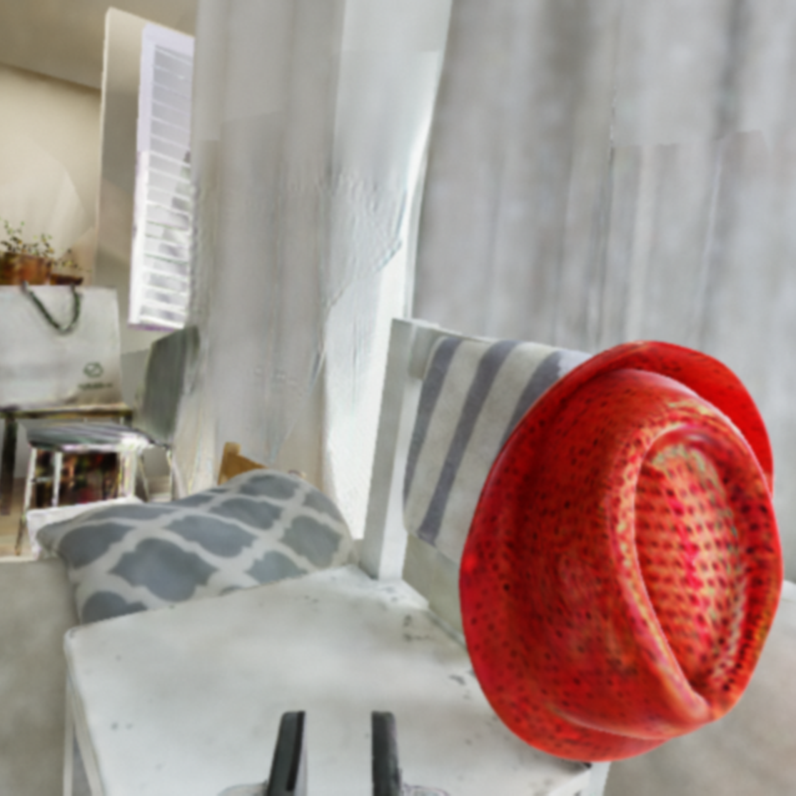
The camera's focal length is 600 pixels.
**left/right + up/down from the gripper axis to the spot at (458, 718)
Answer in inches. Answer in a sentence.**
Move the gripper 2.9 in right and 4.8 in down.

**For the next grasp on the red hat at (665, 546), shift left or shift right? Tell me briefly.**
Right, no doubt.

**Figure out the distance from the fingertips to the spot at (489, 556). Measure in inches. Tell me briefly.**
About 7.8 in.

